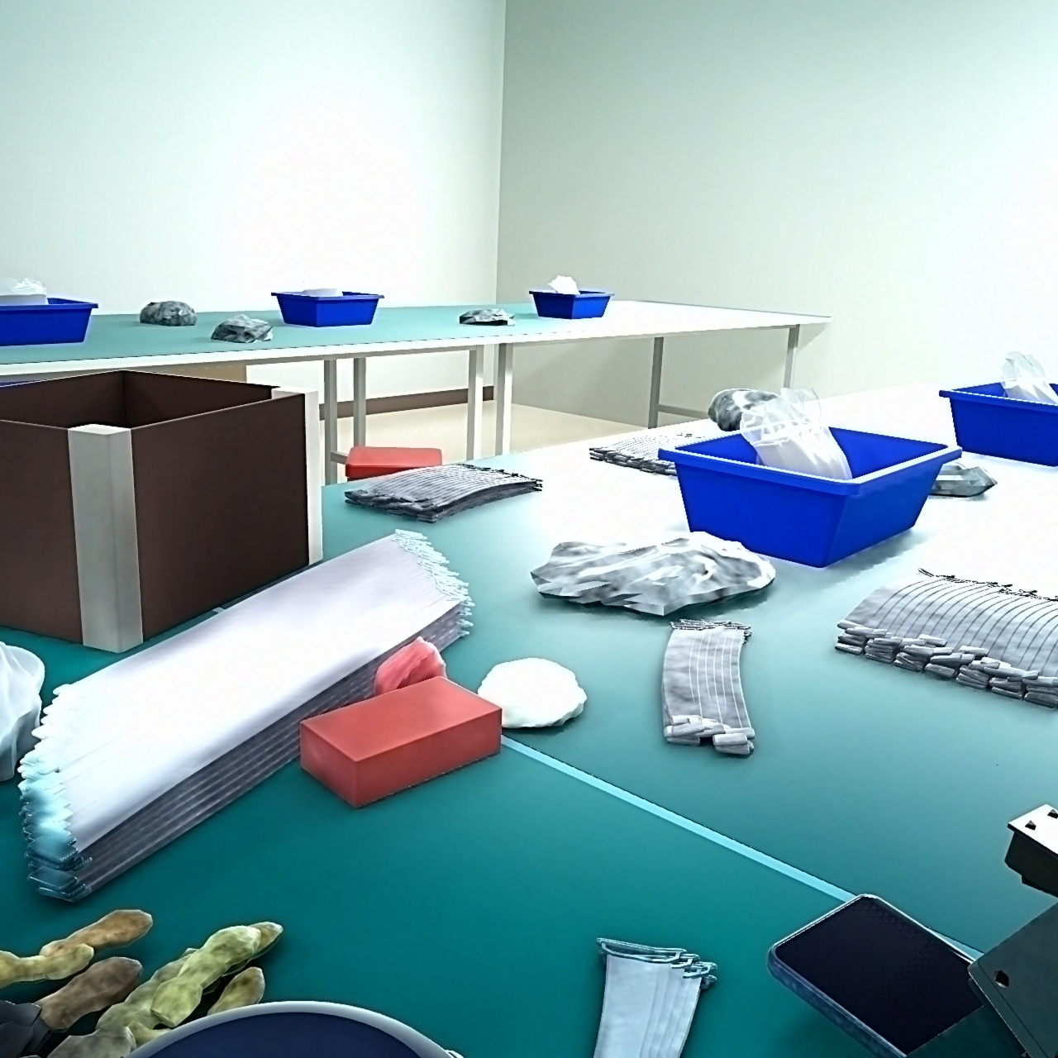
(1) Can you estimate how long the red box is?
(A) 13.8 centimeters
(B) 19.4 centimeters
Solution: (A) 13.8 centimeters
